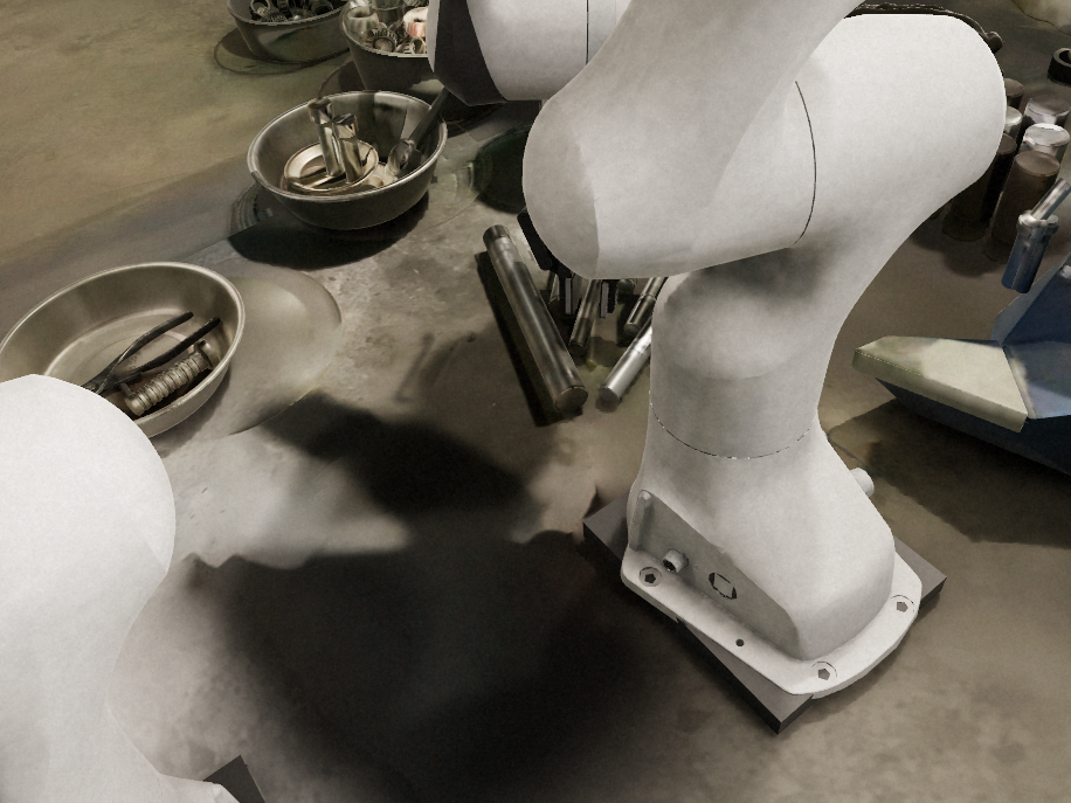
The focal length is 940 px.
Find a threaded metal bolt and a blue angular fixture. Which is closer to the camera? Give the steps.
Threaded metal bolt: pixel (186, 372), depth ≈ 87.8 cm
Blue angular fixture: pixel (1050, 338), depth ≈ 71.7 cm
Depths: 71.7 < 87.8
Answer: blue angular fixture
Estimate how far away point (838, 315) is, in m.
0.520
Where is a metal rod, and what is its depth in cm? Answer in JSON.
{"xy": [594, 297], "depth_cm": 92.1}
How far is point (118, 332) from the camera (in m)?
0.958
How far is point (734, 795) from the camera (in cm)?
59.5
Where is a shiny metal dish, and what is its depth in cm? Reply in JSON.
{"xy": [309, 160], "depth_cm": 111.5}
